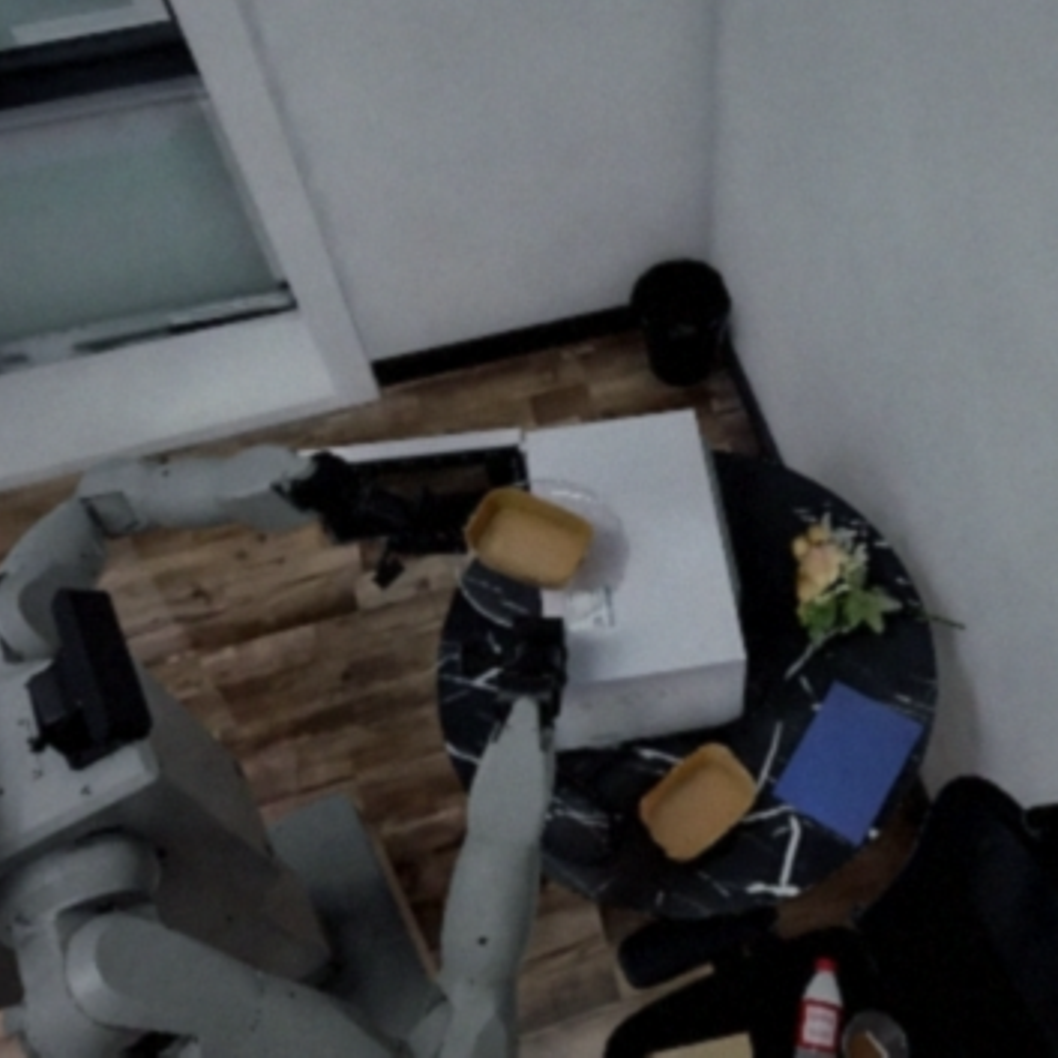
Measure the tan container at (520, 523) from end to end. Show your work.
Real size ≈ 16.4 cm
Edge pixels: (476, 513), (580, 565)
Size in pixels = sqrt((580 - 476)^2 + (565 - 513)^2) = 116 px
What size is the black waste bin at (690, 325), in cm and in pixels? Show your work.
Real size ≈ 32.6 cm
Edge pixels: (667, 261), (704, 379)
Size in pixels = sqrt((704 - 667)^2 + (379 - 261)^2) = 124 px
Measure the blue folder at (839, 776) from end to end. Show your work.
Real size ≈ 20.9 cm
Edge pixels: (815, 819), (880, 704)
Size in pixels = sqrt((880 - 815)^2 + (819 - 704)^2) = 132 px
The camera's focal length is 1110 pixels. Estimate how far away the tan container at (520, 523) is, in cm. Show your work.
Depth = focal length * real size / size in pixels = 1110 * 16.4 / 116 = 156.9 cm
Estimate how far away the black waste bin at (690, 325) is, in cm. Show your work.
Depth = focal length * real size / size in pixels = 1110 * 32.6 / 124 = 291.8 cm
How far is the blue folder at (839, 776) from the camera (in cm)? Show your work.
Depth = focal length * real size / size in pixels = 1110 * 20.9 / 132 = 175.8 cm
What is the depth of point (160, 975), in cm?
109.3
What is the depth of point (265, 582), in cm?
267.2
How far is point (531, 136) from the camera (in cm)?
247.3
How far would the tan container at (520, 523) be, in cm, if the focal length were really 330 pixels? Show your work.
Depth = focal length * real size / size in pixels = 330 * 16.4 / 116 = 46.7 cm
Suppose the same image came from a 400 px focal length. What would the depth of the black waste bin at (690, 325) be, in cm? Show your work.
Depth = focal length * real size / size in pixels = 400 * 32.6 / 124 = 105.2 cm
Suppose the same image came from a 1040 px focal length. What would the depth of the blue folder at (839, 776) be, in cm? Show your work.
Depth = focal length * real size / size in pixels = 1040 * 20.9 / 132 = 164.7 cm
